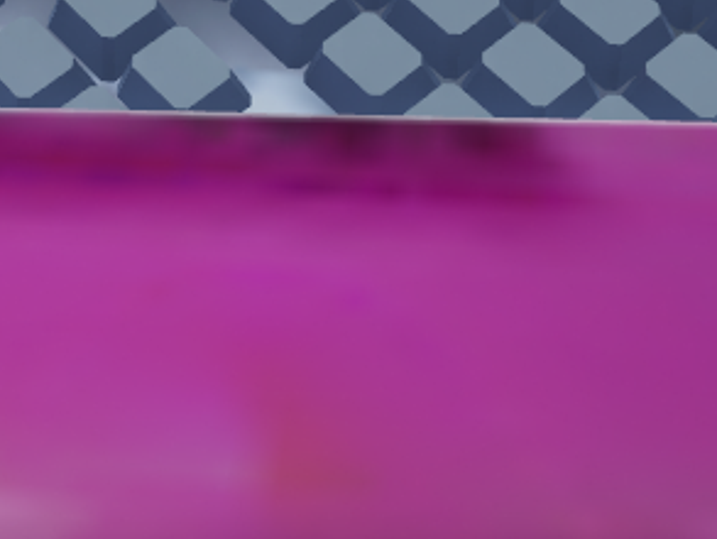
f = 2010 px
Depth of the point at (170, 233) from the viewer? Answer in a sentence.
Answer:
I'd say 60 millimeters.
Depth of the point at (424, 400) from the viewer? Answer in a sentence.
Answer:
I'd say 54 millimeters.
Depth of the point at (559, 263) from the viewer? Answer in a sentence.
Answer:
I'd say 59 millimeters.
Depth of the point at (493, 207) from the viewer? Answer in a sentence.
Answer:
I'd say 61 millimeters.
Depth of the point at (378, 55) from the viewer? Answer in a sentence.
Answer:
I'd say 346 millimeters.
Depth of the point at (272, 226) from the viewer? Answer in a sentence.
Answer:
I'd say 60 millimeters.
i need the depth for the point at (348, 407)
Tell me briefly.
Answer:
53 millimeters from the camera.
